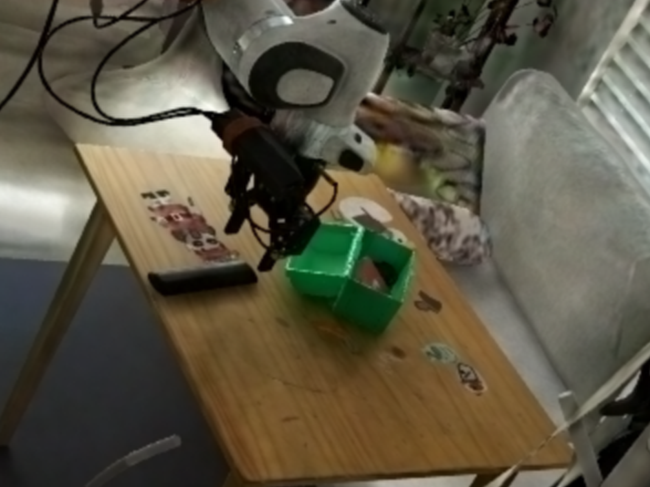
How much extra distance from the camera does the spot at pixel (59, 112) have compared with the green storage box at (355, 298)? Say it as you would aloud.

one hundred ten centimetres

How far away does the black remote control at (218, 279) sit from the point where this was shot? Say it as you would aloud.

one hundred seventy-one centimetres

How far off is the spot at pixel (461, 323) from whoever took this picture? Say it as you would aloud.

one hundred eighty-nine centimetres

From the camera, how far is the spot at pixel (130, 469)? Say it as you would aloud.

two hundred seventeen centimetres

please estimate depth for the spot at pixel (548, 391)
Say it as you would aloud.

two hundred eighty-four centimetres

Which one is farther, camera-wise: the spot at pixel (99, 371) or the spot at pixel (548, 261)?

the spot at pixel (548, 261)

Distance of the spot at pixel (424, 352) from the lens? Say it as you would aloud.

one hundred seventy-nine centimetres

